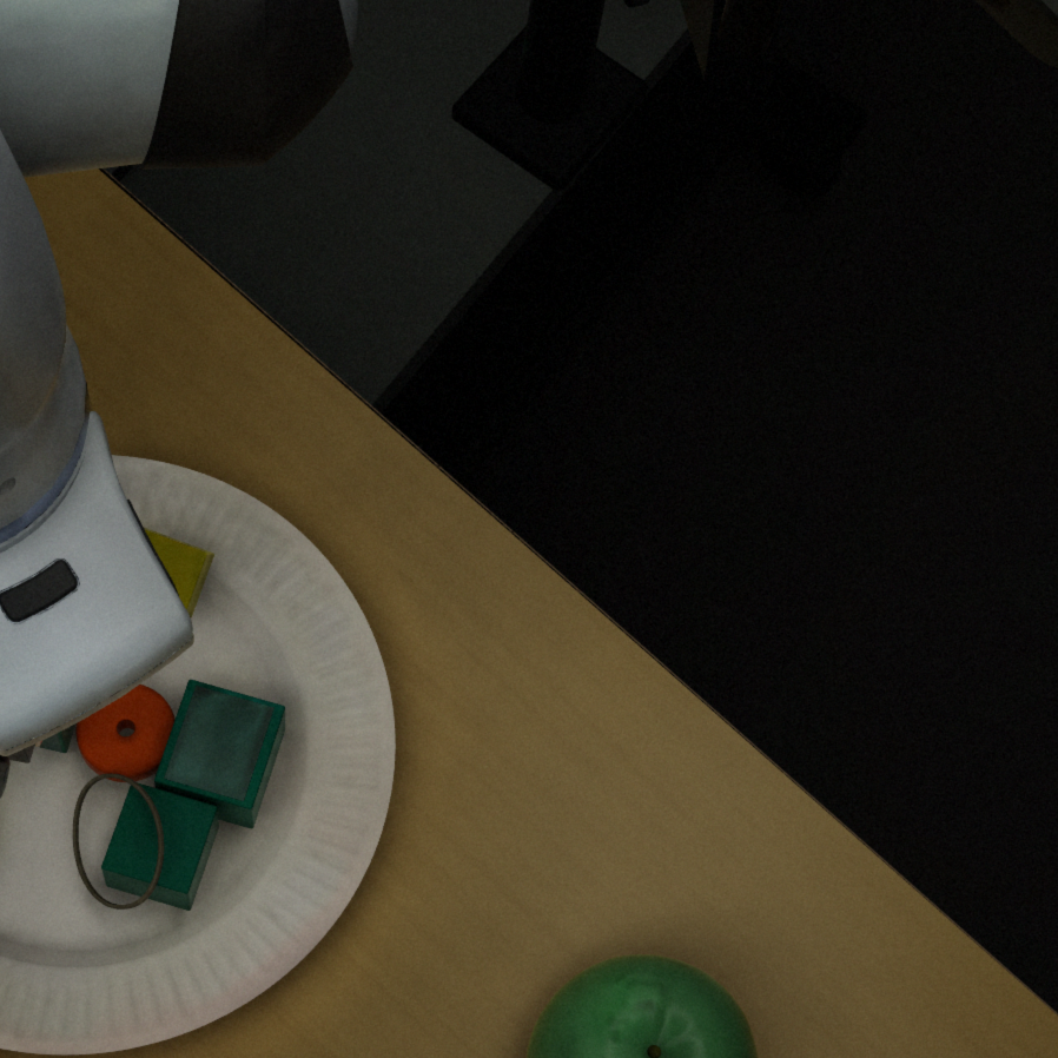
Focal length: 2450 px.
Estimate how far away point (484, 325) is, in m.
1.877
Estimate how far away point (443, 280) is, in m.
1.107
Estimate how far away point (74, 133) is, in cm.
62.0
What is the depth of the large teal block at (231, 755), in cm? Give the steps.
True size: about 3.9 cm
Endpoints: (169, 736), (272, 769)
Apparent size = sqrt((272 - 169)^2 + (769 - 736)^2) = 108 px
Depth = focal length * true size / apparent size = 2450 * 3.9 / 108 = 88.5 cm
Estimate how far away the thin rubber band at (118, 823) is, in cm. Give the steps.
True size: about 4.7 cm
Endpoints: (118, 774), (118, 909)
Apparent size = 909 - 774 = 135 px
Depth = focal length * true size / apparent size = 2450 * 4.7 / 135 = 85.3 cm
